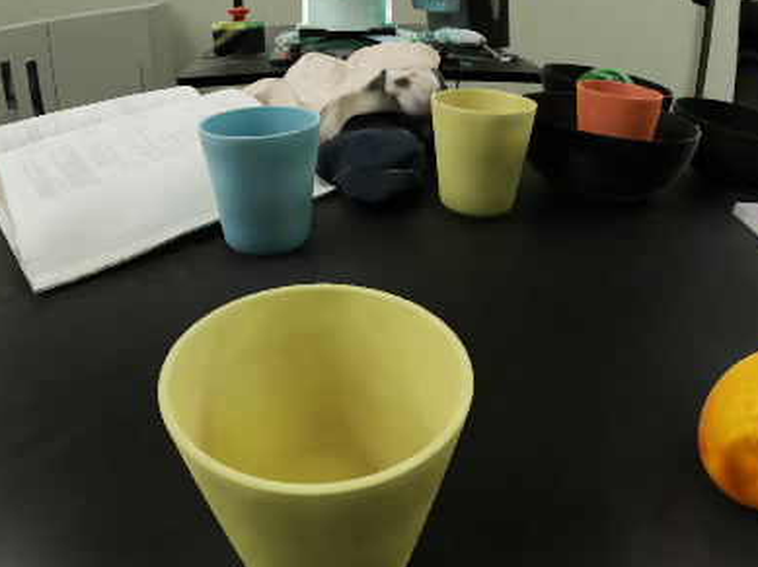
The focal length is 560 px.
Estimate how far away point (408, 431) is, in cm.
16.7
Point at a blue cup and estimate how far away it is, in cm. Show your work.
Pixel: (252, 172)
Opposite edges: (210, 180), (313, 180)
Span in the image = 313 - 210 = 103 px
Real span ≈ 6.3 cm
Distance = focal length * real span / span in the image = 560 * 6.3 / 103 = 34.3 cm
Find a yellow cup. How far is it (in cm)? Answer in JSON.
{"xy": [322, 384], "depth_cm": 17.8}
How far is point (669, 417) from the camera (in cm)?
21.7
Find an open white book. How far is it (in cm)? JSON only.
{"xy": [108, 211], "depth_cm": 36.0}
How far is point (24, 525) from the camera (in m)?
0.168
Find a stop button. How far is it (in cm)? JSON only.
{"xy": [242, 41], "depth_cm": 93.5}
